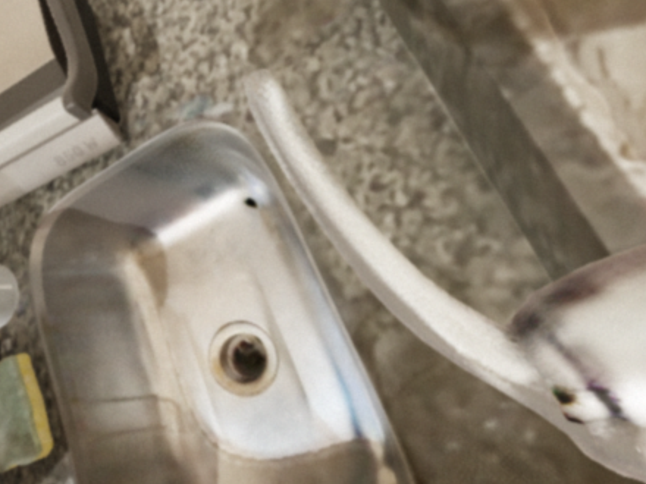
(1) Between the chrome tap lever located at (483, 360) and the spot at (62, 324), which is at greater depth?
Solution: spot at (62, 324)
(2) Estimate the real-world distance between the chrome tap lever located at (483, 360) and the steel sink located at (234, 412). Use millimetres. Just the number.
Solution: 453
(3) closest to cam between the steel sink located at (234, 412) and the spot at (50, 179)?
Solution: spot at (50, 179)
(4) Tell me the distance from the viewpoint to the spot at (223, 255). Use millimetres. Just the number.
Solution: 481
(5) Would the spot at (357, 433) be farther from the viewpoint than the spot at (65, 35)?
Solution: Yes
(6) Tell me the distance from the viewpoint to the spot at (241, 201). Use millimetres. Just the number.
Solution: 481
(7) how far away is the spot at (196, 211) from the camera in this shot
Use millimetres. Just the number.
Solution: 480
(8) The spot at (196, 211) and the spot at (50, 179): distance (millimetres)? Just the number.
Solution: 184
